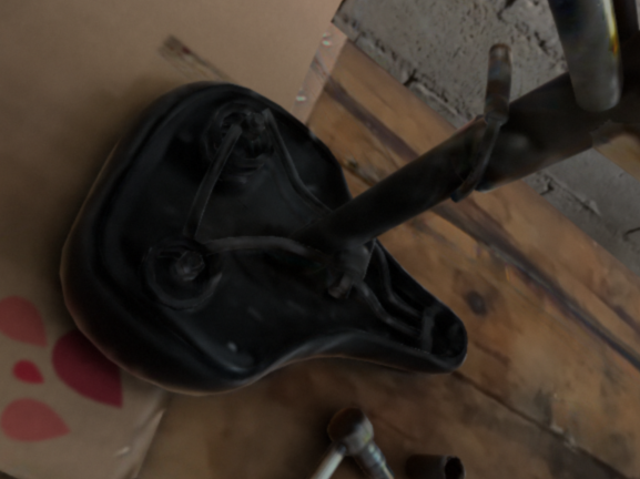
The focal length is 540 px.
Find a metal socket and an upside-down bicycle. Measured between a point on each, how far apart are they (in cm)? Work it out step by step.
Metal socket: at (427, 466), depth ≈ 36.4 cm
Upside-down bicycle: at (258, 266), depth ≈ 34.0 cm
Gap across the image ≈ 17.5 cm
Depth gap = 36.4 - 34.0 = 2.4 cm
Straight-line distance = √(gap across the image² + depth gap²) = √(17.5² + 2.4²) = 17.7 cm
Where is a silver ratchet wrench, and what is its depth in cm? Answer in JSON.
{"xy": [358, 444], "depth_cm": 33.9}
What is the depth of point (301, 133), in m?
0.35
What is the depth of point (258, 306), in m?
0.32
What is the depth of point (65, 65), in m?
0.34
